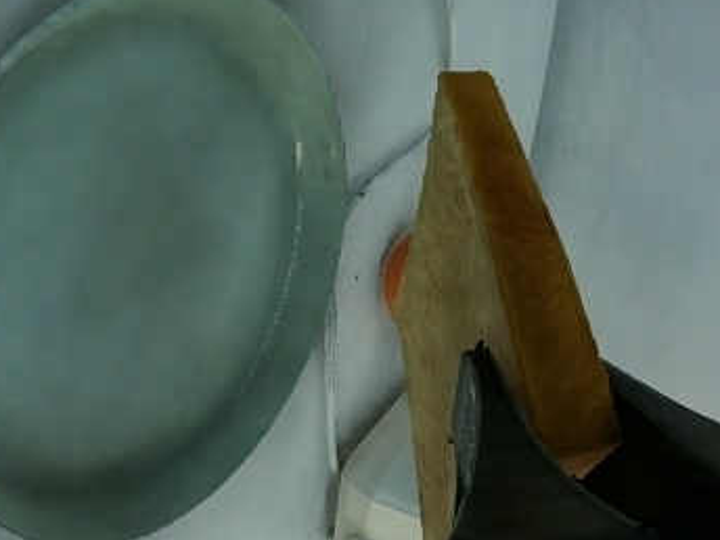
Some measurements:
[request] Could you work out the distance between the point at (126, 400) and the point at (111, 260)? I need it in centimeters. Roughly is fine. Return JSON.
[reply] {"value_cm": 5}
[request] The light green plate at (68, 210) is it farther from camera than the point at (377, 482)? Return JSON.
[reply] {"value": false}
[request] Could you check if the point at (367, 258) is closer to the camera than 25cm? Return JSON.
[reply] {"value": false}
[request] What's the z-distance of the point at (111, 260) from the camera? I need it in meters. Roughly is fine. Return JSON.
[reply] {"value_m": 0.16}
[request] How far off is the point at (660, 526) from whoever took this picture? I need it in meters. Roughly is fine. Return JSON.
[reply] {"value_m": 0.07}
